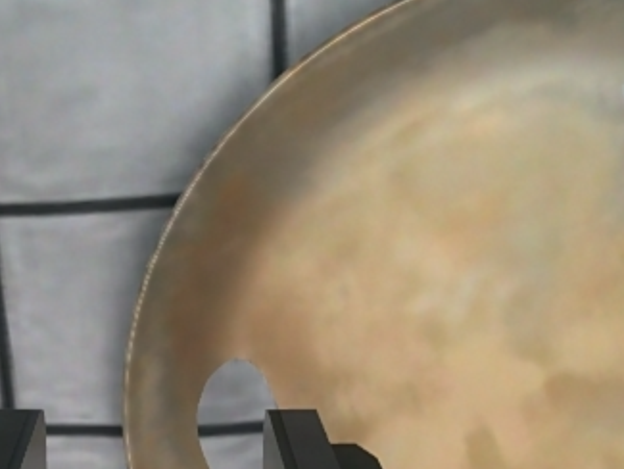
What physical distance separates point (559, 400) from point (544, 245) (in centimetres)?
2.7

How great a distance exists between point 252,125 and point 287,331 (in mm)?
36

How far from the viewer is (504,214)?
0.19 m

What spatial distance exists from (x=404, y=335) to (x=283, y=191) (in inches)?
1.23

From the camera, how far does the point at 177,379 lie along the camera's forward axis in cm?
18.3

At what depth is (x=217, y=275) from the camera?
18.1cm

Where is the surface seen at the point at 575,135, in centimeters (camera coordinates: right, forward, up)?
(4.0, 18.6, 1.5)

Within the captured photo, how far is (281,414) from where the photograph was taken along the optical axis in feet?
0.50

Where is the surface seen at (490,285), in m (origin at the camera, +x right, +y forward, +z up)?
(0.028, 0.189, -0.008)

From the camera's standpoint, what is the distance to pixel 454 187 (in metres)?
0.18

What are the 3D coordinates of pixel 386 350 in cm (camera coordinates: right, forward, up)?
(1.2, 18.9, -1.9)

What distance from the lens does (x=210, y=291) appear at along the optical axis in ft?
0.60

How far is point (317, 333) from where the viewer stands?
0.19m

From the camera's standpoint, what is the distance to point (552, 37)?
180 mm

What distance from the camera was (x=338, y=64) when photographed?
17.1 cm
